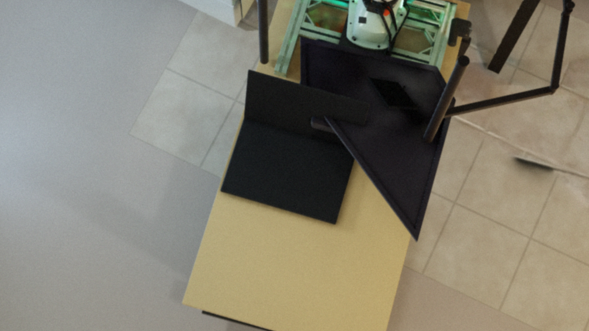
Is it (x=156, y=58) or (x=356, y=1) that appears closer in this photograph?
(x=356, y=1)

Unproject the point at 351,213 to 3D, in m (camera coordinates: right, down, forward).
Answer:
(0.175, 0.147, 3.171)

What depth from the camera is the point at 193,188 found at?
393.1 centimetres

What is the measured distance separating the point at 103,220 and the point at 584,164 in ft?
6.076

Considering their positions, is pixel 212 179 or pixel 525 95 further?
pixel 212 179

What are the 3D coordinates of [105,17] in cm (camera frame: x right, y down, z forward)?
(-75.6, -59.3, 412.3)

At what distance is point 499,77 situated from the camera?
4.079 m

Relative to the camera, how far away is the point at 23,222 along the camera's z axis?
388.3 centimetres

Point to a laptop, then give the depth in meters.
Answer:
(281, 115), 3.163 meters

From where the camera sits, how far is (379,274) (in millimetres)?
3120

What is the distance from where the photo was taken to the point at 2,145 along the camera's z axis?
3966 mm

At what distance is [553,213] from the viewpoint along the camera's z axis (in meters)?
3.927

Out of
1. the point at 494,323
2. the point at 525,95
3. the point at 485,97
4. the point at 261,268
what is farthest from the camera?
the point at 485,97

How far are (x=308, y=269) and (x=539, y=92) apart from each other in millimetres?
858

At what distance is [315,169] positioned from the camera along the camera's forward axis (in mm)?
3189

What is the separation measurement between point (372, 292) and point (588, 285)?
114.2 centimetres

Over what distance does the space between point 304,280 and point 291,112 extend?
0.511 metres

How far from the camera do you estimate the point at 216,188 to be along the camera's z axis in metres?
3.932
